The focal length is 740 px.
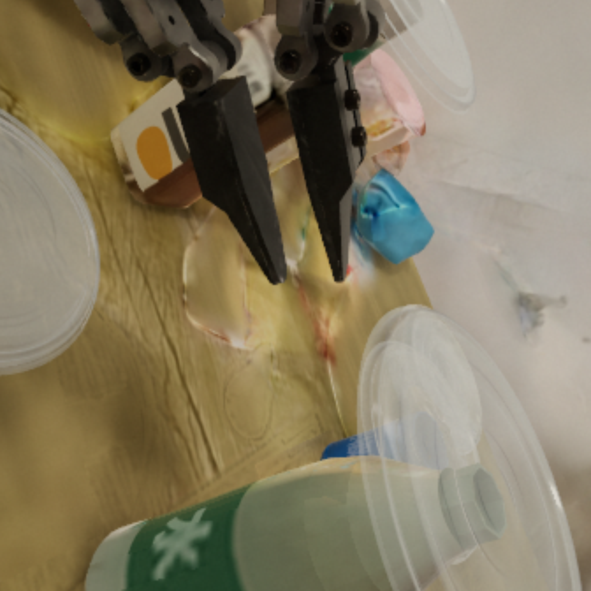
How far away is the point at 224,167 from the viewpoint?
192 millimetres

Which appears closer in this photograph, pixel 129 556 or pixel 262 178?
pixel 262 178

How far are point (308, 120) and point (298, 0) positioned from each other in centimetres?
3.2

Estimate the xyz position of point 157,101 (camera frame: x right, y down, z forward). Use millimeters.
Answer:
(-80, -114, 429)

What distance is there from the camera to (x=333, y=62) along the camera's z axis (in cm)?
17.5

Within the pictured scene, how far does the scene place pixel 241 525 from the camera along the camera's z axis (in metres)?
0.281

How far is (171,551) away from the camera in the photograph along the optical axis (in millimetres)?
299

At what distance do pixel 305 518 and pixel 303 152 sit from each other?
140mm

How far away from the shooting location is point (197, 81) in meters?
0.176

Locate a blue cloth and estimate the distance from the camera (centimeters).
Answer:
[387, 229], 66.1 centimeters

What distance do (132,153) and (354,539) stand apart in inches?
10.95

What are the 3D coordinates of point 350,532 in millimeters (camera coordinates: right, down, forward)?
(19, 80, 254)

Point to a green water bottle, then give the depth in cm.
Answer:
[326,560], 25.7 cm

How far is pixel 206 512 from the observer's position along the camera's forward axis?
30.0cm

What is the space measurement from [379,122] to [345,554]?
0.422 metres

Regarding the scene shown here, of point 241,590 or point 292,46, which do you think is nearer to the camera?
point 292,46

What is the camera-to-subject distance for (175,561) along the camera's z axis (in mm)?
295

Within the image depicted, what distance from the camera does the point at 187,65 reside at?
17.5cm

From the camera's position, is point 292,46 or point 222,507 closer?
point 292,46
